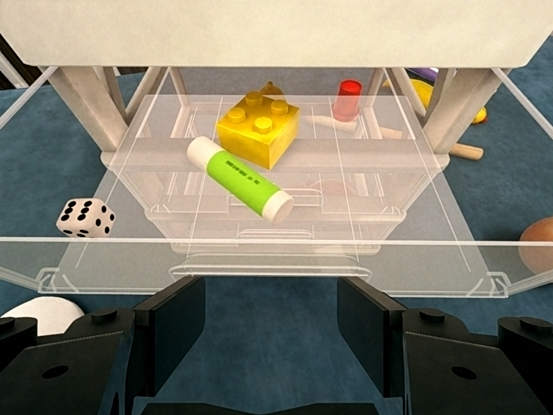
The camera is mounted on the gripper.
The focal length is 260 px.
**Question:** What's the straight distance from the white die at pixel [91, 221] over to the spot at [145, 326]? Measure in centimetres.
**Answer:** 6.9 cm

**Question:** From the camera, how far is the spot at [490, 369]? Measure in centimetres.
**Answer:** Approximately 3.1 cm.

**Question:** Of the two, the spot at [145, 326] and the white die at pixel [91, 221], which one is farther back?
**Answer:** My answer is the white die at pixel [91, 221].

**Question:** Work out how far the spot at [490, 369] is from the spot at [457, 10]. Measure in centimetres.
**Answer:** About 10.9 cm apart.

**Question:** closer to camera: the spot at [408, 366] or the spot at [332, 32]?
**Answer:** Looks like the spot at [408, 366].

